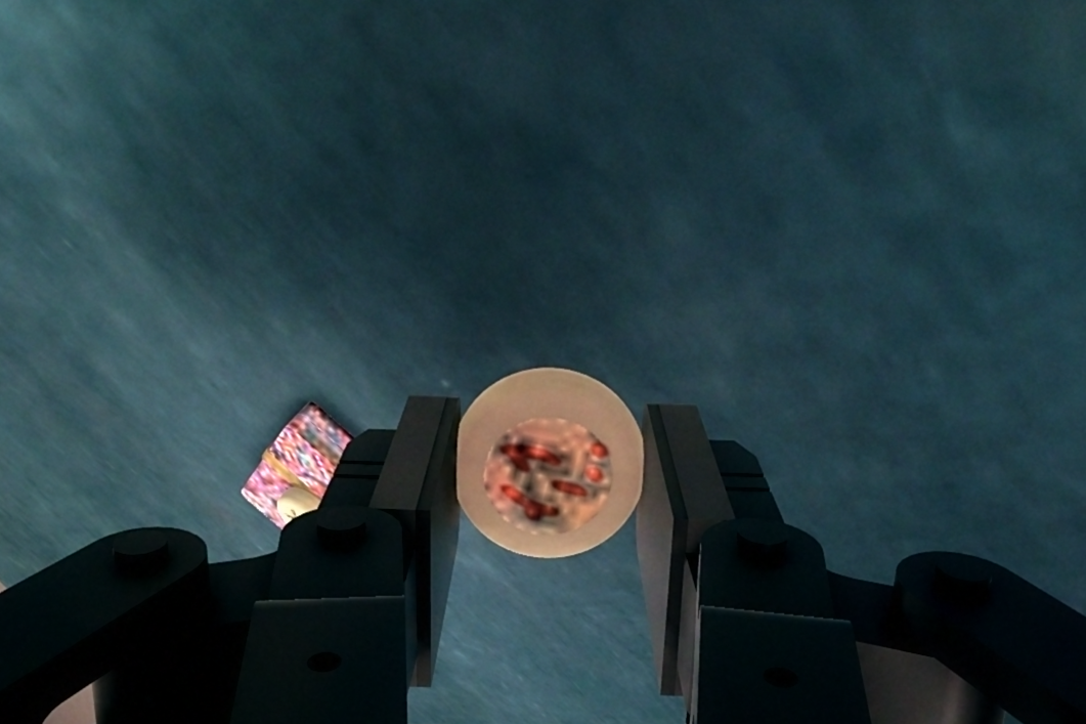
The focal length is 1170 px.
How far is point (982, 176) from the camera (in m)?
0.247
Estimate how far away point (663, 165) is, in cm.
29.0
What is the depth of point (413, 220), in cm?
35.5
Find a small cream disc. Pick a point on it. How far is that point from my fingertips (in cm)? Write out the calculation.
Where the fingertips would meet: pixel (549, 486), depth ≈ 15.5 cm
Small cream disc: pixel (570, 435), depth ≈ 15.3 cm
Forward = object depth - fingertip depth = 15.3 - 15.5 = -0.2 cm
Right of the fingertips ≈ 0.3 cm
Down from the fingertips ≈ -0.7 cm
Total distance = sqrt(forward^2 + right^2 + down^2) = sqrt((-0.2)^2 + 0.3^2 + (-0.7)^2) = 0.8 cm
